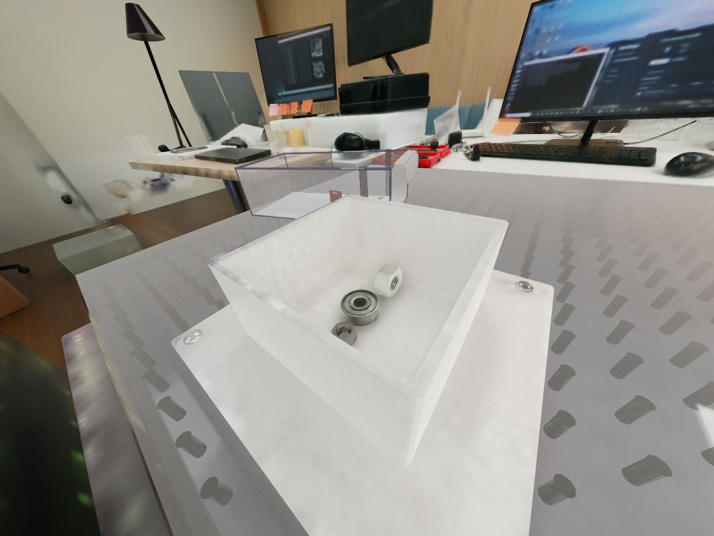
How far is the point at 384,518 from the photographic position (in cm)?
7.0

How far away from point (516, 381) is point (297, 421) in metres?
0.10

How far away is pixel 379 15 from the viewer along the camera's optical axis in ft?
3.24

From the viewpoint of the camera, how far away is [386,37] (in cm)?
100.2

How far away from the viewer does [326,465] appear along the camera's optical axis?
3.21 inches

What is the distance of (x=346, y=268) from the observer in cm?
17.9

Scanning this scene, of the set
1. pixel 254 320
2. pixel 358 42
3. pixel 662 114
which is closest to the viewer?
pixel 254 320

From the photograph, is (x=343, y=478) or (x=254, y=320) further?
(x=254, y=320)

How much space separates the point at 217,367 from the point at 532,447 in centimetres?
14.3

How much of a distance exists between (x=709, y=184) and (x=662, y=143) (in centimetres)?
49.3

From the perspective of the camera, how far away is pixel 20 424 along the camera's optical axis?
10.6cm

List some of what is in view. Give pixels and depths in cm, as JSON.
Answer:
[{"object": "metal hex nut", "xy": [387, 276], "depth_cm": 13.8}, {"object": "metal ring", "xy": [360, 296], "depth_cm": 14.0}, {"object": "mouse", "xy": [692, 163], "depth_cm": 45.2}, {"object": "keyboard", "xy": [498, 148], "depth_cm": 77.1}]

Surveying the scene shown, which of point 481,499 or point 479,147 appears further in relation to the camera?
point 479,147

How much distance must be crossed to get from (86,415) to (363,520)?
0.22 meters

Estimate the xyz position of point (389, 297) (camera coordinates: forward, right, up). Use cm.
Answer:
(14.7, 2.2, -2.0)

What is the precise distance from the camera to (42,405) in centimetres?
12.6

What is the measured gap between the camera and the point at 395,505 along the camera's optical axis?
0.07 metres

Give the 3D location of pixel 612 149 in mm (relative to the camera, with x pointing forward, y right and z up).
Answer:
(629, 721, 333)
